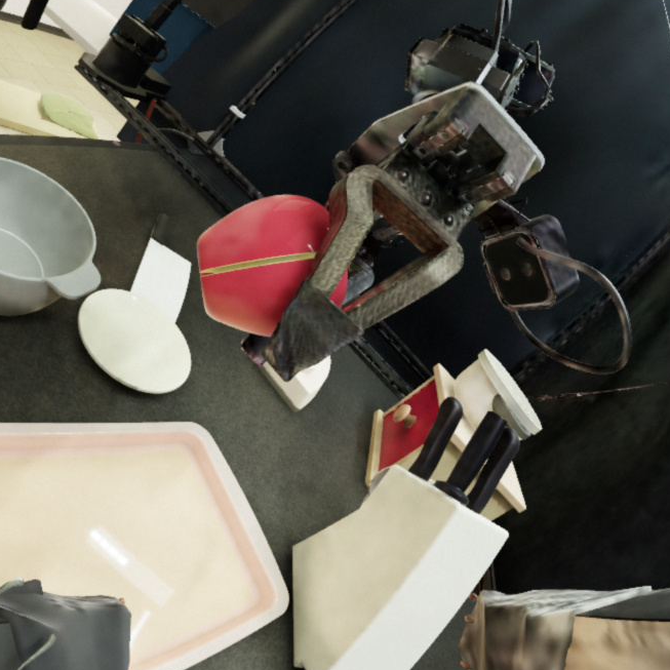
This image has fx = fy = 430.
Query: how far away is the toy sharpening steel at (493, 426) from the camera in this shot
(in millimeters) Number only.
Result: 234
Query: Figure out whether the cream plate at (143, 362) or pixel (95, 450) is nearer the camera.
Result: pixel (95, 450)
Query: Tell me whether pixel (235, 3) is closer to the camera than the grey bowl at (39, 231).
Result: Nope.
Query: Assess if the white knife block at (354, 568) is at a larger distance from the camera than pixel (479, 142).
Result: Yep.
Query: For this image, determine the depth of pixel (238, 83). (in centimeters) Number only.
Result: 73.4
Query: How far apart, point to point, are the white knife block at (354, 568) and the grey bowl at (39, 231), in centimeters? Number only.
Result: 33.0
